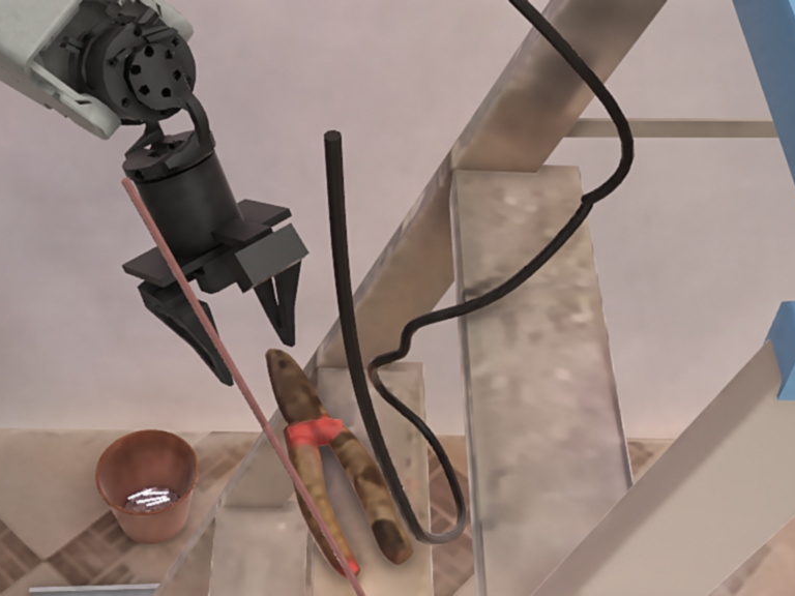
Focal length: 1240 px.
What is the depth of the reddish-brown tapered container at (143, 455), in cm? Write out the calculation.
Physical span ~ 13.9 cm
Opposite edges: (123, 435), (182, 527)
Apparent span = sqrt((182 - 123)**2 + (527 - 435)**2) = 109 px
Distance from the camera = focal length * physical span / apparent span = 1240 * 13.9 / 109 = 158.1 cm
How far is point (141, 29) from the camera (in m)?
0.763
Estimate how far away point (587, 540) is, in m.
0.511
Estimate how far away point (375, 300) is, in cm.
89.3
